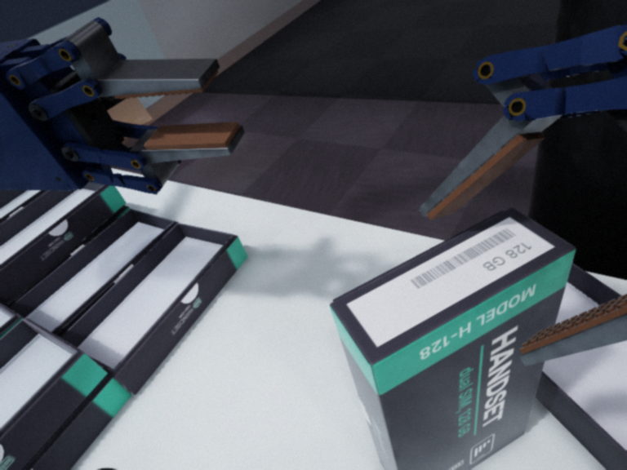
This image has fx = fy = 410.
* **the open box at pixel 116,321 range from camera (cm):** 47.4
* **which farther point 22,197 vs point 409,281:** point 22,197
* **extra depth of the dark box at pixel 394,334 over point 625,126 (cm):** 4.3
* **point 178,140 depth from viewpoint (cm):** 22.9
